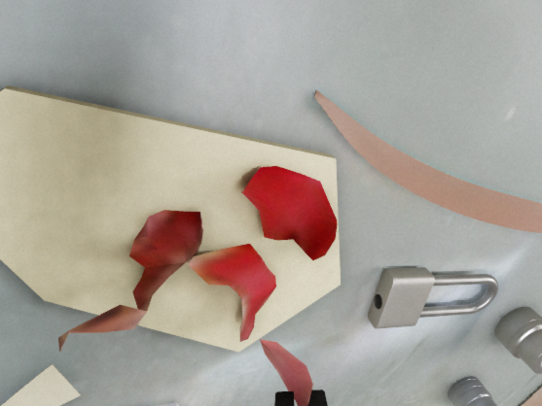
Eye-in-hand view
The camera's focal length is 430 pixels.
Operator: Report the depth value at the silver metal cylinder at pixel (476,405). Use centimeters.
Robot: It's about 36.6 cm away.
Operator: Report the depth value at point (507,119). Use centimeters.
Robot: It's about 26.9 cm away.
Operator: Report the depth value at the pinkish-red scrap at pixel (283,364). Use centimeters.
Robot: It's about 16.4 cm away.
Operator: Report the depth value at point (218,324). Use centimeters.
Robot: It's about 27.6 cm away.
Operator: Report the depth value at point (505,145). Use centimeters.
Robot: It's about 27.8 cm away.
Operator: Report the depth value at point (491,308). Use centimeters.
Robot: It's about 35.2 cm away.
